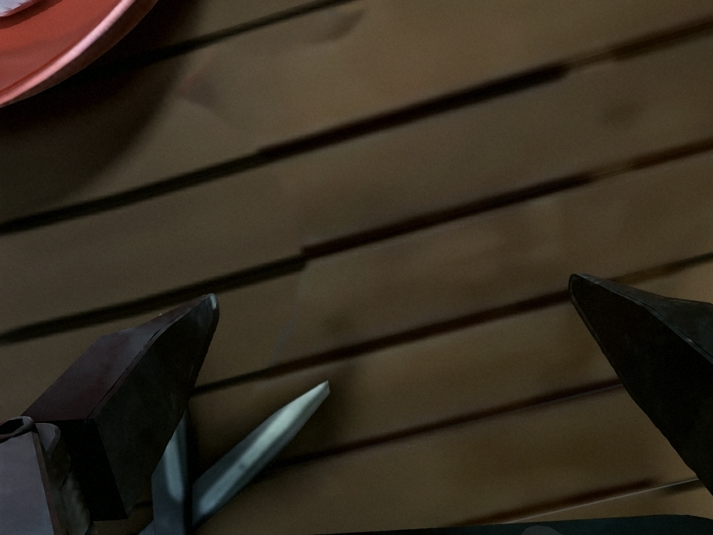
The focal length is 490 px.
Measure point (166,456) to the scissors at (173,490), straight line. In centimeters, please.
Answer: 2.2 cm
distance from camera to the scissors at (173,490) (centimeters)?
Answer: 28.0 cm
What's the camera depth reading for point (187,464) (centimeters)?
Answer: 27.7 cm
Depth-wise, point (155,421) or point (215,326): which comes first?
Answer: point (155,421)
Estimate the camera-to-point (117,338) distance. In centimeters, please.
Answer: 9.5 cm
